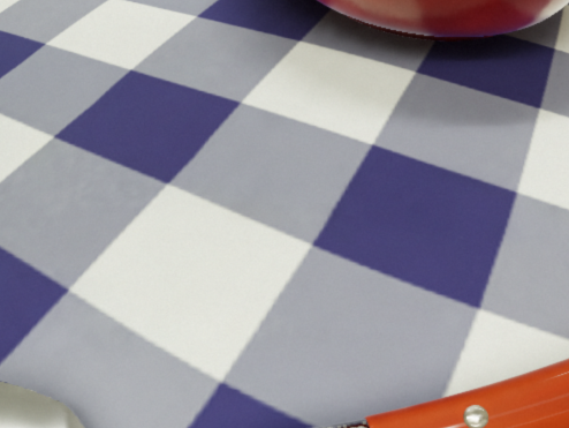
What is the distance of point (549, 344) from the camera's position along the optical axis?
0.128m

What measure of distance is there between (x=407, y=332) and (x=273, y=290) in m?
0.032

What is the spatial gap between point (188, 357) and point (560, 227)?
9.9 cm

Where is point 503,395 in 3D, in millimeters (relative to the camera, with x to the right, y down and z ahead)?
(42, 35, 108)

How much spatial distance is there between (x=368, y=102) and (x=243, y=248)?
0.223 feet

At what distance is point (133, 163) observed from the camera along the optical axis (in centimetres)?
16.8

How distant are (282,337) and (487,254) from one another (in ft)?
0.180

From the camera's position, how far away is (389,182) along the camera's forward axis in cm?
16.2

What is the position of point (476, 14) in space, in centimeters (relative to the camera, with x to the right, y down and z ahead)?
(6.1, -6.0, 17.6)

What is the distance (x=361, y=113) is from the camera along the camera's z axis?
182mm

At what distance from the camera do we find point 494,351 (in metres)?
0.127

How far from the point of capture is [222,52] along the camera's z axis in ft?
0.678

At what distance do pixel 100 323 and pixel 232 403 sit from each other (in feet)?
0.118

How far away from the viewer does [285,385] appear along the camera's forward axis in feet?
0.404

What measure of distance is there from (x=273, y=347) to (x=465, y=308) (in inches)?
1.76

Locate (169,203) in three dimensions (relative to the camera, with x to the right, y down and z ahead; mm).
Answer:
(-30, -3, 158)

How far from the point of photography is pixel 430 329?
0.132 metres

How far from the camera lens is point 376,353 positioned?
128 millimetres
